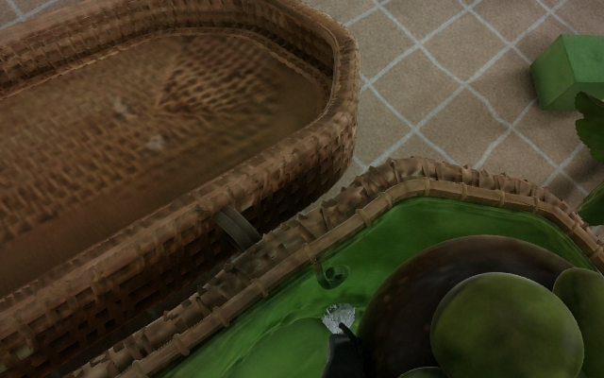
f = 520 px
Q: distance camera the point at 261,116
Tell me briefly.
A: Looks like 231 millimetres.
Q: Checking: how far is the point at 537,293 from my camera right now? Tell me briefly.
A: I'd estimate 81 millimetres.
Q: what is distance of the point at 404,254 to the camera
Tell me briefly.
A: The depth is 206 millimetres.
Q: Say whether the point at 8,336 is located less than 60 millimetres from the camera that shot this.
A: No
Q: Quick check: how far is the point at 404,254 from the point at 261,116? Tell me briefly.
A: Around 87 millimetres.
